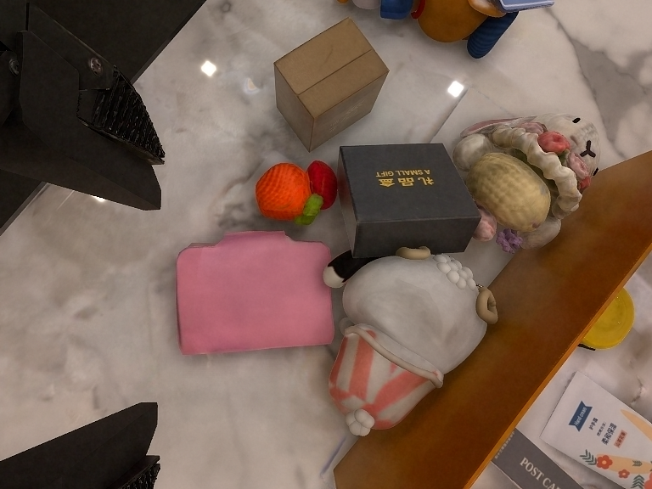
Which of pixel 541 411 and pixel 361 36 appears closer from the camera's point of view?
pixel 361 36

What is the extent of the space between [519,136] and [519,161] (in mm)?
15

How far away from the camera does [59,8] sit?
421mm

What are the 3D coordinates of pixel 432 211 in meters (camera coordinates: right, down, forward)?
(0.061, -0.019, 0.223)

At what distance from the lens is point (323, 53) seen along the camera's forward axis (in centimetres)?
23.5

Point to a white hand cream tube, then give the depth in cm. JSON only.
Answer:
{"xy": [605, 440], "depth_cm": 26.5}

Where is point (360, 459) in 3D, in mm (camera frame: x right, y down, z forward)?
(21, 134, 242)

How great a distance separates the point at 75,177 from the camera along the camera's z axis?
0.406 ft

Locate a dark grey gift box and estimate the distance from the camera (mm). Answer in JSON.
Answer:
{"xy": [427, 182], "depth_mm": 239}

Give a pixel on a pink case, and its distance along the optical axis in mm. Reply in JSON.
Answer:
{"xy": [285, 278], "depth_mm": 253}

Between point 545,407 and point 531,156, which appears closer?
point 531,156

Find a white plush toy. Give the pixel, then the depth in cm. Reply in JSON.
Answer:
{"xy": [393, 360], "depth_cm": 21.5}

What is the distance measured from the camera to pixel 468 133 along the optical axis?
0.919ft

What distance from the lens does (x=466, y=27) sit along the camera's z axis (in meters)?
0.28

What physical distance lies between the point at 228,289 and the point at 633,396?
0.30 meters

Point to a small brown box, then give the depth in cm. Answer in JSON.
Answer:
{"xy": [316, 82], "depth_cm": 23.2}

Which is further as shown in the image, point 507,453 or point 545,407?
point 545,407

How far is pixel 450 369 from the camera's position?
22.6 centimetres

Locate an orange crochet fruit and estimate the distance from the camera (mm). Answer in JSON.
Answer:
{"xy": [312, 186], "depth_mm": 256}

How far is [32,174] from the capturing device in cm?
12.0

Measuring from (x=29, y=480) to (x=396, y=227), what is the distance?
0.596 feet

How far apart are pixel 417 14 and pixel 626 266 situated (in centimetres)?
22.1

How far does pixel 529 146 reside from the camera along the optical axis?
219mm
